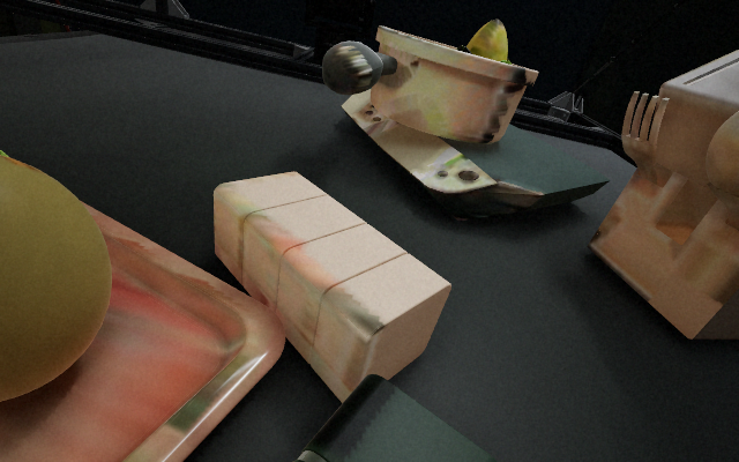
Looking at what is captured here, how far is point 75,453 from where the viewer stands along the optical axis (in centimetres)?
8.9

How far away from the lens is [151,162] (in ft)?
0.724

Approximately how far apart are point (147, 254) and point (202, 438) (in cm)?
7.6

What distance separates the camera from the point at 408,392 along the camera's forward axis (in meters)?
0.124

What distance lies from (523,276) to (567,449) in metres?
0.095

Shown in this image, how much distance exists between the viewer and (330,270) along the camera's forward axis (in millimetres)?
111

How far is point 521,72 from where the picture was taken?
23.6 centimetres

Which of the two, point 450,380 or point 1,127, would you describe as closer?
point 450,380

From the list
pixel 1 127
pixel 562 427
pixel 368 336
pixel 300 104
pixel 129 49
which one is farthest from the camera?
pixel 129 49

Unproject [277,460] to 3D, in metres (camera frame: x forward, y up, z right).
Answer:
(0.098, -0.062, -0.025)

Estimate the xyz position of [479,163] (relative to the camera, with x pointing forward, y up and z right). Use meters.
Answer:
(0.242, 0.045, 0.073)

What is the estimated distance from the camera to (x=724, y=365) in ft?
0.559

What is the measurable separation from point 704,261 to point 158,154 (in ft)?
0.997

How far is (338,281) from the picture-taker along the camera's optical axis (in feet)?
0.356

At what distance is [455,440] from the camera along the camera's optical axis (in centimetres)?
7.4

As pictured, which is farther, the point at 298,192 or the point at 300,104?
the point at 300,104

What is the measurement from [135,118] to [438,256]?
9.65 inches
